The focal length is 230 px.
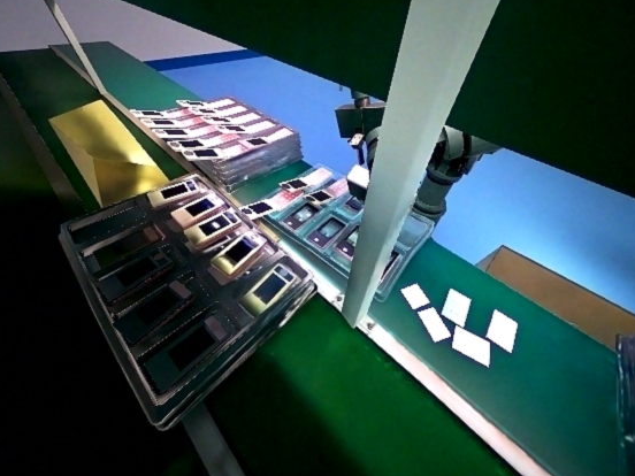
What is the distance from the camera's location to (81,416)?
1.271ft

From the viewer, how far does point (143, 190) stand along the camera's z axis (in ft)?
2.283

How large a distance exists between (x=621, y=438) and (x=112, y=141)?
1.313 m

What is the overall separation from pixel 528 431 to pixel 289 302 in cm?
44.9

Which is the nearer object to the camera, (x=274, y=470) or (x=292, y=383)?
(x=274, y=470)

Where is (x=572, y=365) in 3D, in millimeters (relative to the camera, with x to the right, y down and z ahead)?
(505, 248, 445)

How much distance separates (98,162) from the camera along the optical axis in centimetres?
63.2

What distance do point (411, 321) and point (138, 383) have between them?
1.540 ft

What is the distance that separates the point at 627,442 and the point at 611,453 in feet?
0.117

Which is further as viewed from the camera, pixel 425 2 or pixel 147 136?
pixel 147 136

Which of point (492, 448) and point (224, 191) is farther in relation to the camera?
point (224, 191)

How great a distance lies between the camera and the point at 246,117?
860 mm

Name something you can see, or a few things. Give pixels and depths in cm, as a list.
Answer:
- clear plastic tray (346, 217): 64.5 cm
- grey metal post (443, 54): 13.2 cm
- yellow packaging (98, 125): 74.0 cm
- phone (129, 273): 44.6 cm
- flat white block (505, 336): 47.0 cm

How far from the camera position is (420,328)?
1.578 ft

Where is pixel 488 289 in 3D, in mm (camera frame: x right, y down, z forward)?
(414, 120, 542)

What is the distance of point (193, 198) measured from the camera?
57.8 cm

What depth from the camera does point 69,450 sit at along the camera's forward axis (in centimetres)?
36.5

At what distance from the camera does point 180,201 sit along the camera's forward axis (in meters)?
0.592
